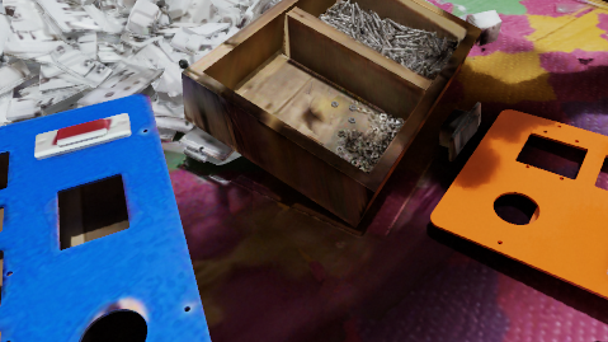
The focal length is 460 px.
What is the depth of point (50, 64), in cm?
38.3
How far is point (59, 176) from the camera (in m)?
0.283
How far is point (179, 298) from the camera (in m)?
0.230
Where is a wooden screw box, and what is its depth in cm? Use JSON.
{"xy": [246, 104], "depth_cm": 30.0}
